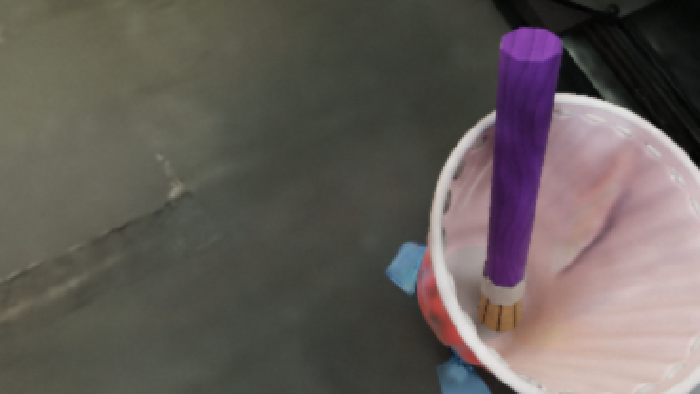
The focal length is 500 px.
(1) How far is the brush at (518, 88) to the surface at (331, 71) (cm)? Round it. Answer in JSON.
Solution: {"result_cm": 16}
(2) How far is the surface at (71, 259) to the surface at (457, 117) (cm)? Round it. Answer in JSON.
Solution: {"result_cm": 19}
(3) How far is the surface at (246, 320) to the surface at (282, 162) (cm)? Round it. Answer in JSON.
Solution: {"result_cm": 8}
